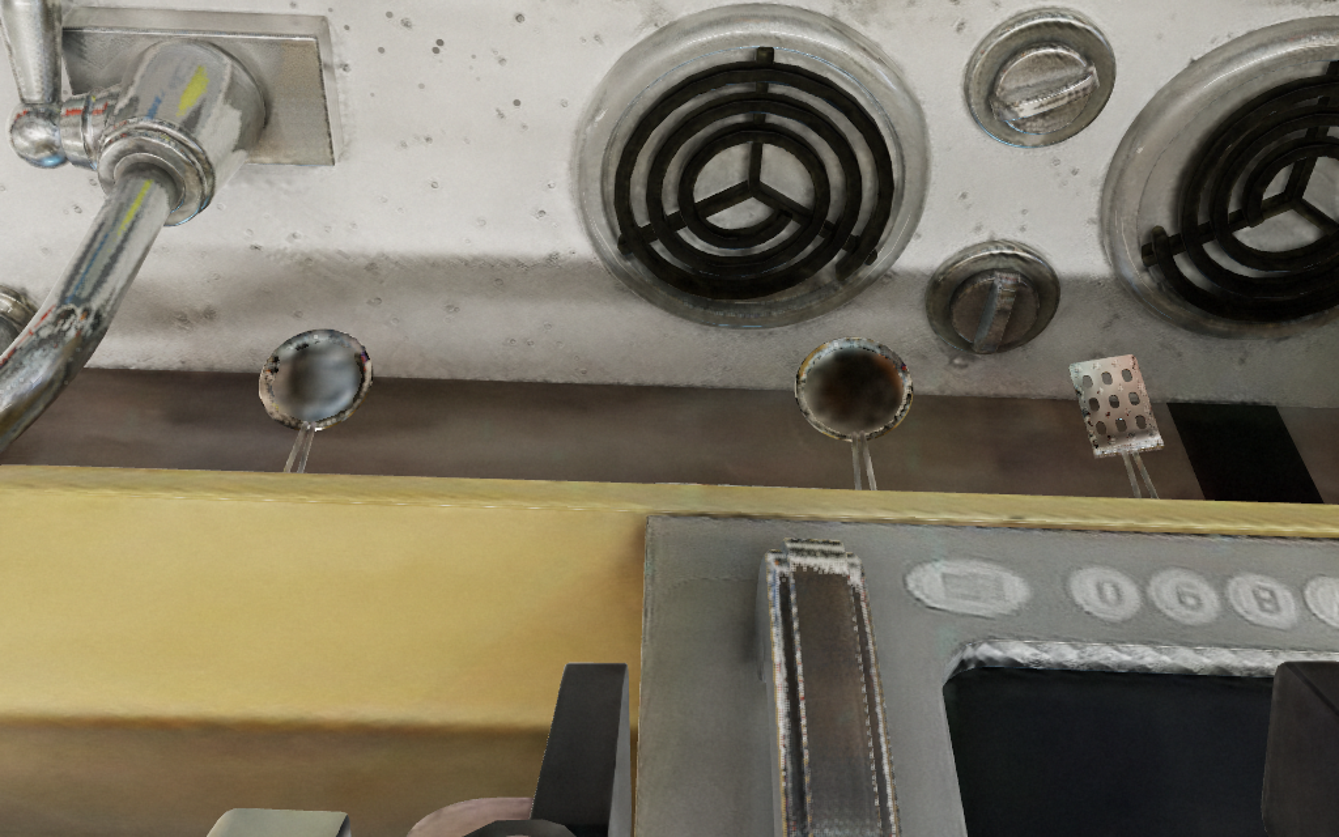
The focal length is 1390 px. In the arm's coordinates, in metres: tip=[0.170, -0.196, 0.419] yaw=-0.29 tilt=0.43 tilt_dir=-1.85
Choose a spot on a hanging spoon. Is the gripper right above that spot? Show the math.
Hanging spoon: at (858, 404)
Where the gripper would land: above the image
Error right in the image ~ 0.028 m
Error up in the image ~ -0.181 m
Image right, in the arm's axes = (cos(yaw), sin(yaw)) = (cos(-0.29), sin(-0.29)) = (0.958, -0.286)
Image up, in the arm's axes = (-sin(yaw), cos(yaw)) = (0.286, 0.958)
Move = error right * image right + error up * image up = 0.028 * (0.958, -0.286) + (-0.181) * (0.286, 0.958) = (-0.025, -0.181) m
New position = tip + move = (0.170, -0.196) + (-0.025, -0.181) = (0.145, -0.377) m
Length of the move = sqrt((-0.025)**2 + (-0.181)**2) = 0.183 m
Lined up (within 0.02 m)? 0.183 >= 0.02, so no
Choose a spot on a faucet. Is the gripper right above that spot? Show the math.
Faucet: at (47, 348)
Where the gripper would land: above the image
Error right in the image ~ -0.203 m
Error up in the image ~ -0.088 m
Image right, in the arm's axes = (cos(yaw), sin(yaw)) = (cos(-0.29), sin(-0.29)) = (0.958, -0.286)
Image up, in the arm's axes = (-sin(yaw), cos(yaw)) = (0.286, 0.958)
Move = error right * image right + error up * image up = -0.203 * (0.958, -0.286) + (-0.088) * (0.286, 0.958) = (-0.220, -0.026) m
New position = tip + move = (0.170, -0.196) + (-0.220, -0.026) = (-0.050, -0.222) m
Length of the move = sqrt((-0.220)**2 + (-0.026)**2) = 0.222 m
Lined up (within 0.02 m)? 0.222 >= 0.02, so no
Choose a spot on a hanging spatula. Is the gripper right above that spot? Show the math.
Hanging spatula: at (1148, 438)
Where the gripper would land: above the image
Error right in the image ~ 0.129 m
Error up in the image ~ -0.186 m
Image right, in the arm's axes = (cos(yaw), sin(yaw)) = (cos(-0.29), sin(-0.29)) = (0.958, -0.286)
Image up, in the arm's axes = (-sin(yaw), cos(yaw)) = (0.286, 0.958)
Move = error right * image right + error up * image up = 0.129 * (0.958, -0.286) + (-0.186) * (0.286, 0.958) = (0.070, -0.215) m
New position = tip + move = (0.170, -0.196) + (0.070, -0.215) = (0.240, -0.411) m
Length of the move = sqrt(0.070**2 + (-0.215)**2) = 0.226 m
Lined up (within 0.02 m)? 0.226 >= 0.02, so no
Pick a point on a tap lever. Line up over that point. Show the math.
Tap lever: at (35, 71)
Where the gripper would land: above the image
Error right in the image ~ -0.247 m
Error up in the image ~ -0.066 m
Image right, in the arm's axes = (cos(yaw), sin(yaw)) = (cos(-0.29), sin(-0.29)) = (0.958, -0.286)
Image up, in the arm's axes = (-sin(yaw), cos(yaw)) = (0.286, 0.958)
Move = error right * image right + error up * image up = -0.247 * (0.958, -0.286) + (-0.066) * (0.286, 0.958) = (-0.256, 0.007) m
New position = tip + move = (0.170, -0.196) + (-0.256, 0.007) = (-0.086, -0.189) m
Length of the move = sqrt((-0.256)**2 + 0.007**2) = 0.256 m
Lined up before moving (within 0.02 m)? 0.256 >= 0.02, so no
